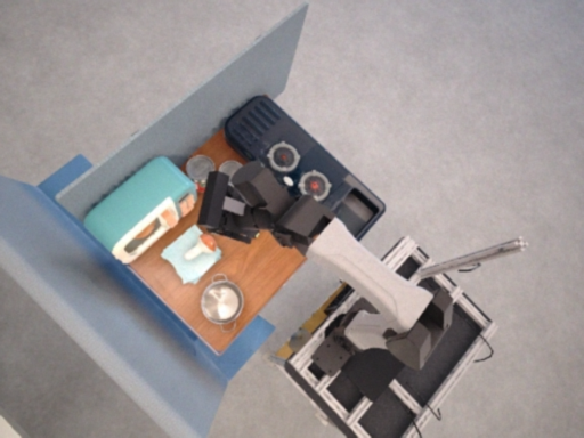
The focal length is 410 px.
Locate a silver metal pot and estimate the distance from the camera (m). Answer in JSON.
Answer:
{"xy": [225, 302], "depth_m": 0.988}

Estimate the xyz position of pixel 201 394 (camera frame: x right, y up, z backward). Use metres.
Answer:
(-0.195, -0.376, -0.882)

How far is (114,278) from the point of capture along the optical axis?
1053mm

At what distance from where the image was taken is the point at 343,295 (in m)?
1.43

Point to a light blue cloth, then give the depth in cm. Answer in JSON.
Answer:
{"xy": [208, 260], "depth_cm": 99.9}

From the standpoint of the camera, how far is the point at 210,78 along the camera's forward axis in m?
0.87

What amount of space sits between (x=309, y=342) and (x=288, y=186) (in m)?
0.39

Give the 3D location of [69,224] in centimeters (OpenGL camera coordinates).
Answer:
(-61.1, -1.4, -112.5)

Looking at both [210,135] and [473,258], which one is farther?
[210,135]

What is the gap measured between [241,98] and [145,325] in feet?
2.01

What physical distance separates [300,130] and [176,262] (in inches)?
18.55

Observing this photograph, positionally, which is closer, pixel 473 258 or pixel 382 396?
pixel 473 258

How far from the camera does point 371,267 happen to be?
0.58 m

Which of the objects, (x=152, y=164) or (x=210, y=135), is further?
(x=210, y=135)

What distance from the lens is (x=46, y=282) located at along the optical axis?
74.2cm

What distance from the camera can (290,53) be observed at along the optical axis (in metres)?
1.11

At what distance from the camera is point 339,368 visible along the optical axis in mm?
966

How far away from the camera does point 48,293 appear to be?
73.1cm

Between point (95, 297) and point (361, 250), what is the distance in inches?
23.24
